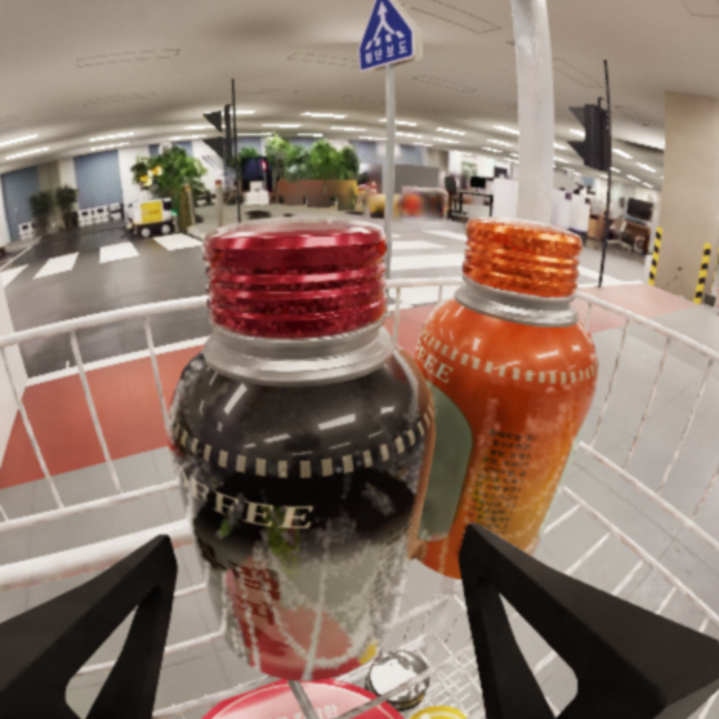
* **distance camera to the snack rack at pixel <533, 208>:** 207 mm.
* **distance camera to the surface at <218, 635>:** 125 mm.
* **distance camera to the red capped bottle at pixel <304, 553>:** 78 mm.
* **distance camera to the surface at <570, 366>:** 114 mm.
